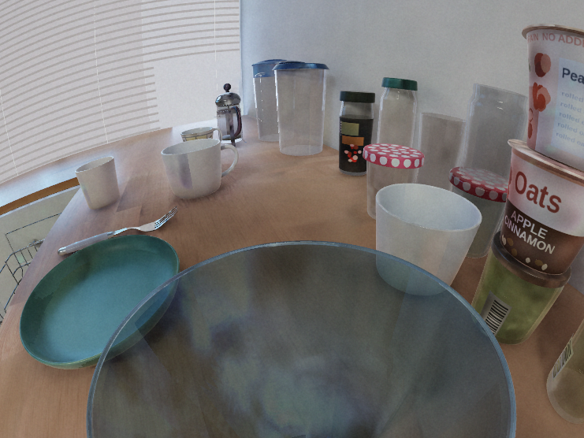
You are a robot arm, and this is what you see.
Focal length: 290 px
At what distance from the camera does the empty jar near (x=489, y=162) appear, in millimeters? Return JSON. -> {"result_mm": 240}
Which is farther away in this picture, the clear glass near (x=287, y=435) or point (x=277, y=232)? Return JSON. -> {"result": "point (x=277, y=232)"}
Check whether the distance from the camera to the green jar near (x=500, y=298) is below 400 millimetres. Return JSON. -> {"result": true}
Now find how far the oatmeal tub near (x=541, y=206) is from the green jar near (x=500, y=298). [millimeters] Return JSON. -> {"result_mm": 80}
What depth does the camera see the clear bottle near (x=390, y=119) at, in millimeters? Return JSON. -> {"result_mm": 407}
